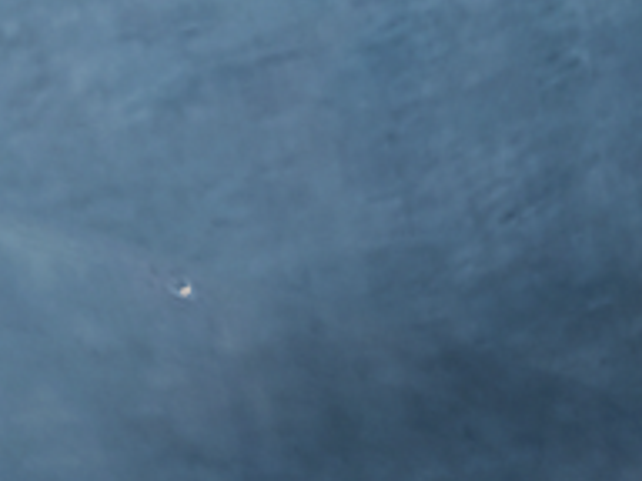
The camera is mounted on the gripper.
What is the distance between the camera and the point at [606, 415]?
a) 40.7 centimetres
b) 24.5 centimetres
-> b
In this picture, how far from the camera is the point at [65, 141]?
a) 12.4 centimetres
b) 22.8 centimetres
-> b
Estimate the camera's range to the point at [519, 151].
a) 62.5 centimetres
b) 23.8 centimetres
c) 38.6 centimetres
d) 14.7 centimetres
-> b
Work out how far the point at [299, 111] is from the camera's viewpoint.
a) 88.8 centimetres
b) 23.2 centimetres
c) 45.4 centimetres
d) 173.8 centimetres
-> b
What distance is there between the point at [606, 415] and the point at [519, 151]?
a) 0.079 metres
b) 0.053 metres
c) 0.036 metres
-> b
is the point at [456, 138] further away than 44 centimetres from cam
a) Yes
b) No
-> b
